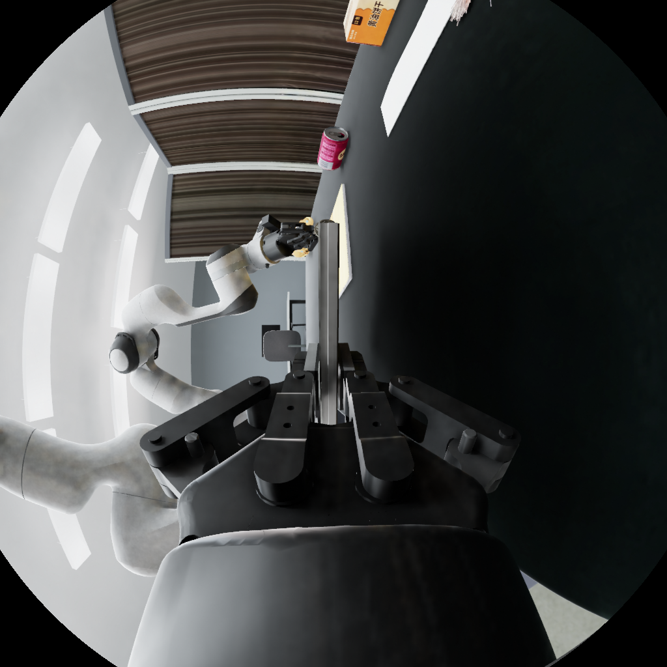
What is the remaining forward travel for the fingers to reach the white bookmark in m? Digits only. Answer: 0.086
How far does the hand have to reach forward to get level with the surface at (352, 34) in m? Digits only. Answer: 0.203
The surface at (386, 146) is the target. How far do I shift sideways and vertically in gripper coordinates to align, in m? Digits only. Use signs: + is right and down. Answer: 0.072, -0.187
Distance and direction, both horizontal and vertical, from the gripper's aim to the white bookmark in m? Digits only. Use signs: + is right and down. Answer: 0.092, -0.277
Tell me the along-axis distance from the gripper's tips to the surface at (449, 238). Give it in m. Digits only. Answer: 0.048
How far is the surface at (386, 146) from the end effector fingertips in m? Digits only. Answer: 0.278
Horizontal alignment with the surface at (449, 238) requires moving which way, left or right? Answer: right
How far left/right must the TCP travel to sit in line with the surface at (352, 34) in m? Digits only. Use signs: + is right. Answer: 0.035
